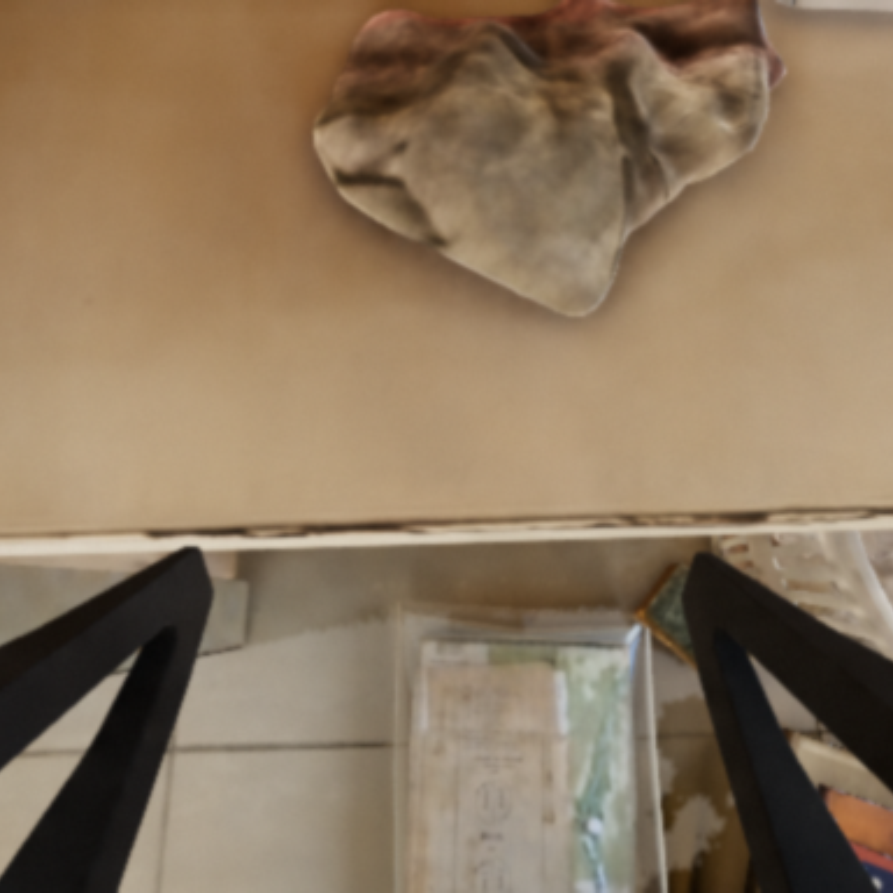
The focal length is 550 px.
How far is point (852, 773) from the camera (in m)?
0.475
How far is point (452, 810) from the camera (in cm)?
46.5
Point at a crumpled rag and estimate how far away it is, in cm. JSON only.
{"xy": [596, 149], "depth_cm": 18.1}
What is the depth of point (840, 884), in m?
0.083
